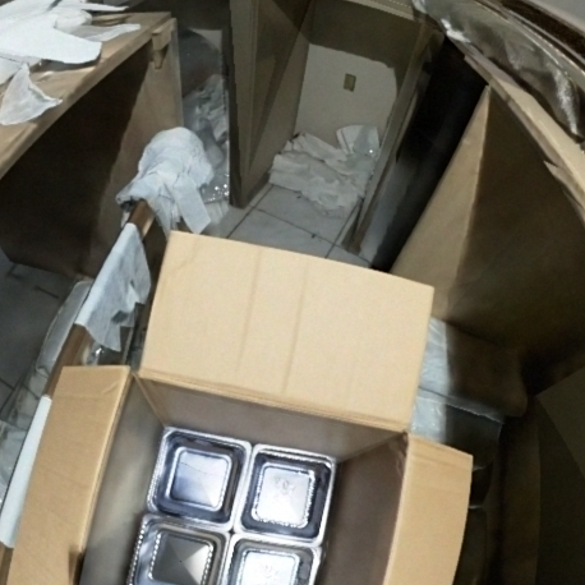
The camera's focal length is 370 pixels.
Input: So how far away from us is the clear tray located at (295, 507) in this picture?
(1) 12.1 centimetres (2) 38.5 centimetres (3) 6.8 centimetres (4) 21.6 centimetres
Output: (2) 38.5 centimetres
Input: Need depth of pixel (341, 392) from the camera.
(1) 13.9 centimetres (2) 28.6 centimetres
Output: (2) 28.6 centimetres
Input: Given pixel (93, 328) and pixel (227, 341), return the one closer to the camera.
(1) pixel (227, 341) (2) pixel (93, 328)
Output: (1) pixel (227, 341)
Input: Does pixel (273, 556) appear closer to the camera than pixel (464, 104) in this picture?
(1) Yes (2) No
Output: (1) Yes
